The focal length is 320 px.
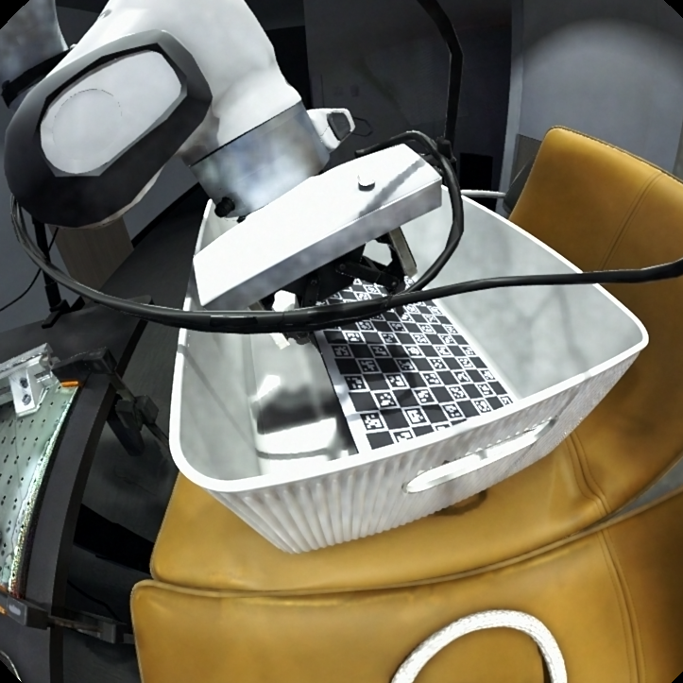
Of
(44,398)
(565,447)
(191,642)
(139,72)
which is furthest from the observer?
(44,398)

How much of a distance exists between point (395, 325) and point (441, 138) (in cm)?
23.2

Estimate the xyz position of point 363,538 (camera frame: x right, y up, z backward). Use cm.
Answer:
(1.7, -15.6, -22.2)

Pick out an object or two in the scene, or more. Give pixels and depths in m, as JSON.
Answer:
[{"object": "white rope", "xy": [402, 674], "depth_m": 0.130}]

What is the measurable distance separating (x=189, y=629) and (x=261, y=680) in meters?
0.065

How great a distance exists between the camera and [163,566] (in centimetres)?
19.2

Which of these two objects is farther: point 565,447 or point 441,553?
point 565,447

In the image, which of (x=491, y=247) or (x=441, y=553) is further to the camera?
(x=491, y=247)

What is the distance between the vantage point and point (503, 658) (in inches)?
5.35

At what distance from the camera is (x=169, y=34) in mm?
90

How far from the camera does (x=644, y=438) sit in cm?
17.4

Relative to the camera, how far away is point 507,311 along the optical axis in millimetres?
304

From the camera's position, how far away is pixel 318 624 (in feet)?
0.541

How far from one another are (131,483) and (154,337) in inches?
34.43

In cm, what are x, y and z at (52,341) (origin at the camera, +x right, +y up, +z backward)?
(-46.1, 0.2, -37.0)

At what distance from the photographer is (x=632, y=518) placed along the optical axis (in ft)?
0.491

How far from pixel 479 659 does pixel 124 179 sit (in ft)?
1.210

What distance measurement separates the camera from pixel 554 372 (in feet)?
0.827
